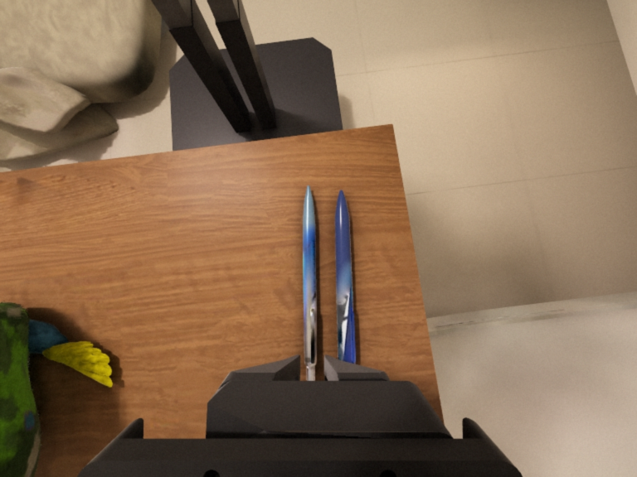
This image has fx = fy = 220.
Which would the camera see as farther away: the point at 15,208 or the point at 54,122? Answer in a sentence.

The point at 54,122 is farther.

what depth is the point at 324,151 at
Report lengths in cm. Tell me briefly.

Around 18.4cm.

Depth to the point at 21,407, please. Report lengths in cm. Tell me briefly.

Estimated at 13.4cm.

